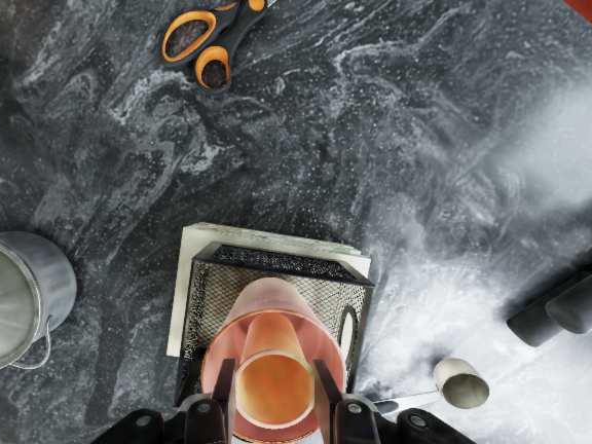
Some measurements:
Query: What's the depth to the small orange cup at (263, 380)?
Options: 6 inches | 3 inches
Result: 6 inches
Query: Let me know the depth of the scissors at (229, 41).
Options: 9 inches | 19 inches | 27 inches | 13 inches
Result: 9 inches
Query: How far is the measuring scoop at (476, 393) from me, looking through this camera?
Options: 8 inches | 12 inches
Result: 12 inches
